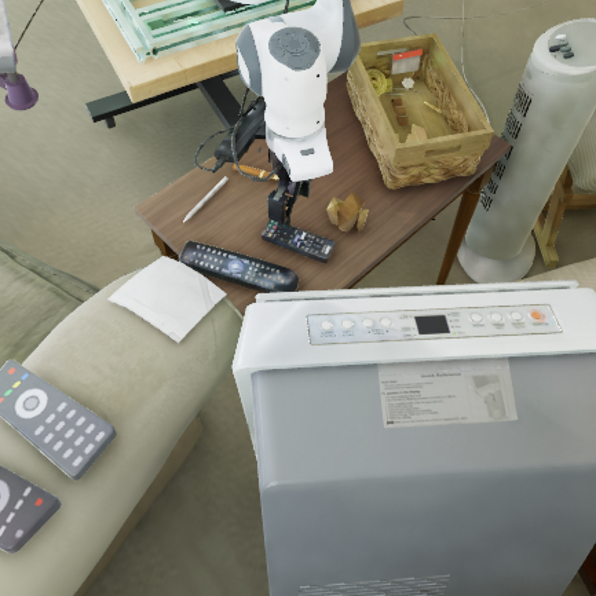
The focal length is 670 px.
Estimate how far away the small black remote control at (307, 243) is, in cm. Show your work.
Actual size ≈ 13.2 cm
Edges: (264, 227), (331, 253)
Size in the image = √((331 - 264)² + (253 - 227)²) = 72 px
Distance from the camera = focal length × actual size / size in the image = 670 × 13.2 / 72 = 122.8 cm
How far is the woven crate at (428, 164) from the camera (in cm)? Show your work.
Actual size ≈ 21.7 cm
Edges: (364, 131), (467, 87)
Size in the image = √((467 - 364)² + (131 - 87)²) = 112 px
Distance from the camera = focal length × actual size / size in the image = 670 × 21.7 / 112 = 129.8 cm
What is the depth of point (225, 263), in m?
1.154
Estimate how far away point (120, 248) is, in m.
1.901
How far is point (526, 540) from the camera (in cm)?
87.7
